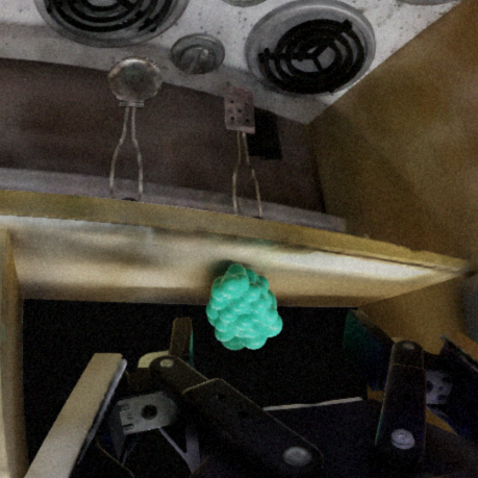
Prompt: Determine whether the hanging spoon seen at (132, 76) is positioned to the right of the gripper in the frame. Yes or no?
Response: no

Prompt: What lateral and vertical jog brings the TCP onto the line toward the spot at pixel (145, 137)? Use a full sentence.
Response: The lateral and vertical move bringing the gripper in line with the spot at pixel (145, 137) is 8.1 cm left and 10.2 cm up.

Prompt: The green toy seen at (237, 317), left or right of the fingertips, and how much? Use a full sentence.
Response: Seen from the wrist camera, the green toy seen at (237, 317) is offset from the fingertips by 1.2 cm left.

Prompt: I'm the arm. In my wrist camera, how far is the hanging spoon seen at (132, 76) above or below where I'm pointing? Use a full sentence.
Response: Measured in the wrist cam image, the hanging spoon seen at (132, 76)'s vertical distance from the end effector's aim line is 15.2 cm up.

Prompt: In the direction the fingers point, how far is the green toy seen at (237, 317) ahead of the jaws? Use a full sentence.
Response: For the fingertips to be even with the green toy seen at (237, 317), the arm must advance 1.7 cm.

